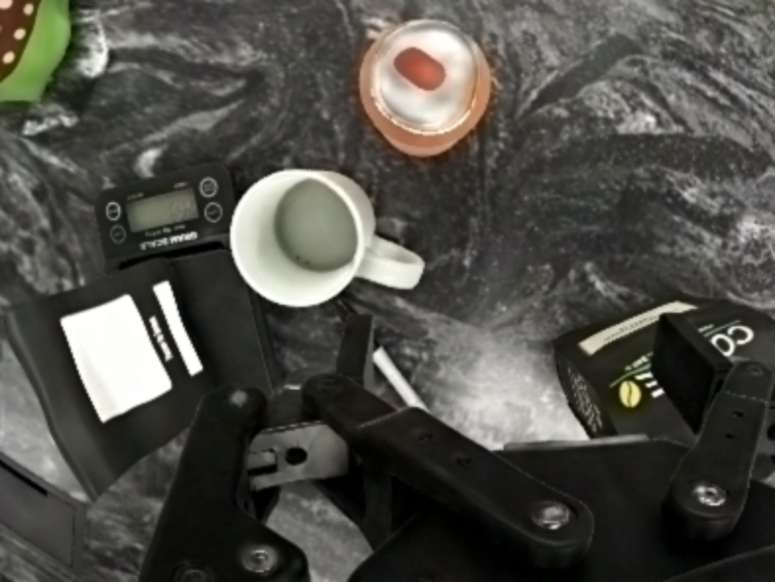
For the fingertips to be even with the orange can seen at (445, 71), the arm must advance 9.4 cm.
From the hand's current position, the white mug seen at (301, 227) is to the left.
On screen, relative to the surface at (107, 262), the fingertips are lower.
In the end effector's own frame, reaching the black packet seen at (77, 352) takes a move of 24.4 cm left, 7.5 cm down and 10.1 cm forward.
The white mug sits 39.6 cm from the camera.
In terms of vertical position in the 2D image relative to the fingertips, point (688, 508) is further down.
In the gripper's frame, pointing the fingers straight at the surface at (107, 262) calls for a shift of 28.6 cm left and 5.4 cm down.
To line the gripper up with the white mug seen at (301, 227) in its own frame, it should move 11.6 cm left and 2.8 cm down.
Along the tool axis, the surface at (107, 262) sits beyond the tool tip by 21.8 cm.
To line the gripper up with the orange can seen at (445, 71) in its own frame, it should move 1.8 cm left and 8.1 cm up.
